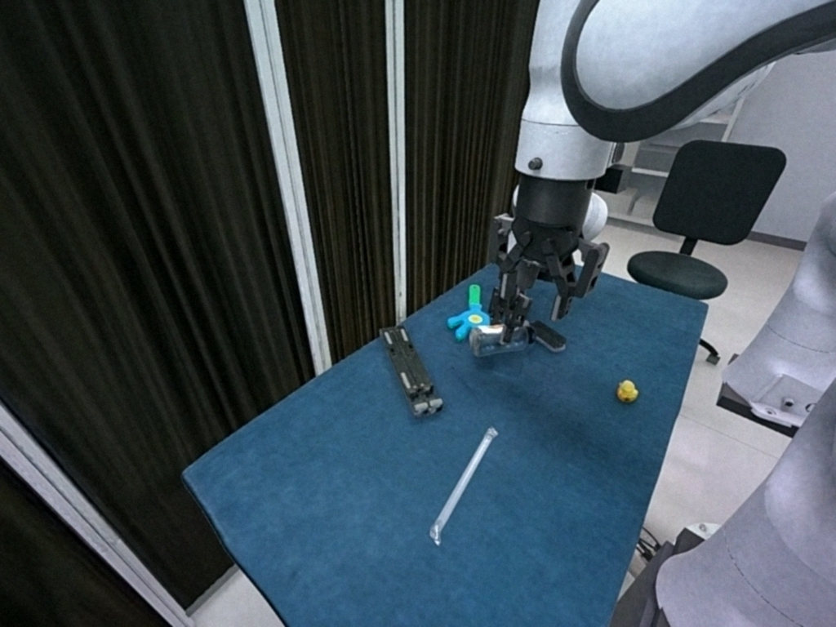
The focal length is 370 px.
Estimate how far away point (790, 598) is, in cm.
31.6
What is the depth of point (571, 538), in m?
0.526
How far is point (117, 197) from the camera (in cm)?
55.9
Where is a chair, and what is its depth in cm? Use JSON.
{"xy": [737, 189], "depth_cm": 178.6}
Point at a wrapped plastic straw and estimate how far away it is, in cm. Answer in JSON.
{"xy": [455, 495], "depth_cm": 56.2}
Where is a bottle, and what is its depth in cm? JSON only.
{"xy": [486, 343], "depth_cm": 74.9}
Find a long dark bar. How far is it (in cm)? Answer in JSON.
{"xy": [406, 361], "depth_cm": 80.2}
